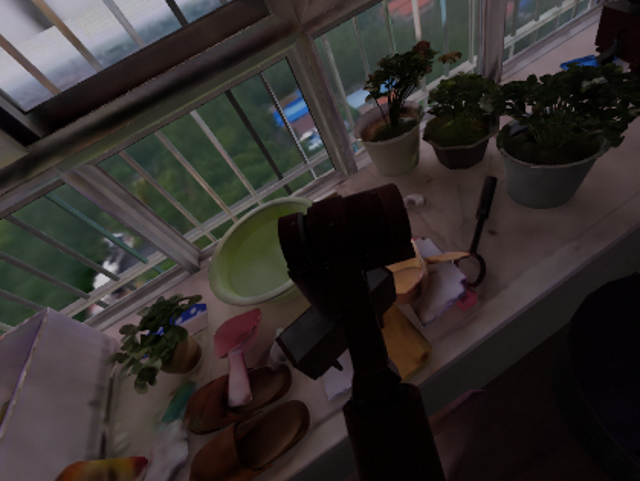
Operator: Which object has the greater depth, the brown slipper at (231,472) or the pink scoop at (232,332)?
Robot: the pink scoop
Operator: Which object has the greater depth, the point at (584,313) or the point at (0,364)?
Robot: the point at (0,364)
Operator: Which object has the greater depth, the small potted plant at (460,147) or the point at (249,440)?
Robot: the small potted plant at (460,147)
